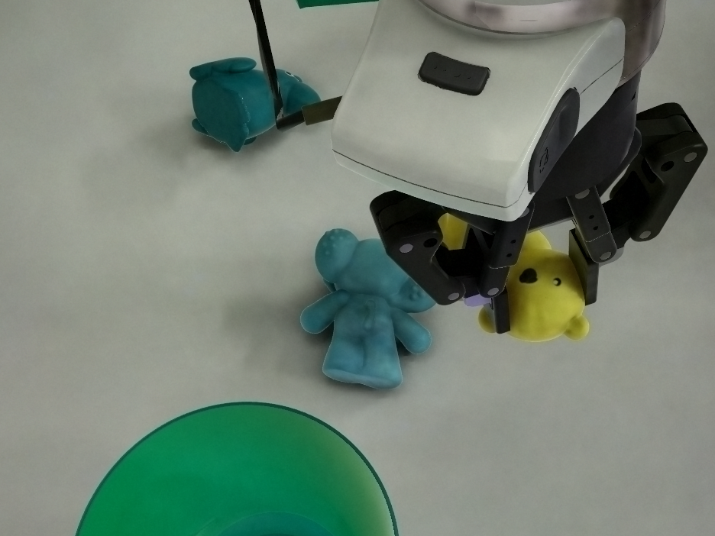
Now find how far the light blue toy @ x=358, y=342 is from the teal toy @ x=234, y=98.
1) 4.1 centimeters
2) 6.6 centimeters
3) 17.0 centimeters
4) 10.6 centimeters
3)
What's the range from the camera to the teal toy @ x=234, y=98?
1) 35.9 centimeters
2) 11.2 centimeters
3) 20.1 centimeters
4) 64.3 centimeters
4)
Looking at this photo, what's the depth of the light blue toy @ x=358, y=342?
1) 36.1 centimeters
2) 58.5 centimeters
2)
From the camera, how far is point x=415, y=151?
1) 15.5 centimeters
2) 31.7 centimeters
2)
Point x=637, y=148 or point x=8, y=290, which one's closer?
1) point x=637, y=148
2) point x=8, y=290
1)
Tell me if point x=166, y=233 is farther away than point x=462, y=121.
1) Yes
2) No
1)
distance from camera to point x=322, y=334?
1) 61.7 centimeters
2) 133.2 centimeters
1)
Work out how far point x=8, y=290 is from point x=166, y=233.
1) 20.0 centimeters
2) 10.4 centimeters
2)
